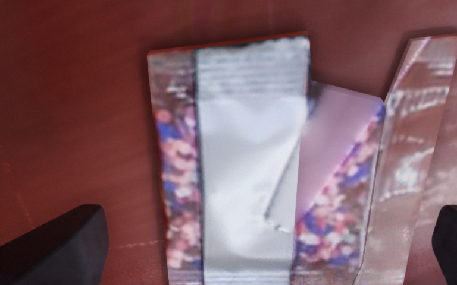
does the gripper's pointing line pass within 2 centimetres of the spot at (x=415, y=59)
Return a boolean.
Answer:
False
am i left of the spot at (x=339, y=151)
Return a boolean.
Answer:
True
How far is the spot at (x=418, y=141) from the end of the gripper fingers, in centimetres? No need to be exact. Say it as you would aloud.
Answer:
Four centimetres.
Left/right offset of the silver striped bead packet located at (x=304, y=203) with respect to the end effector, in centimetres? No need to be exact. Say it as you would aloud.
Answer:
Right by one centimetre.
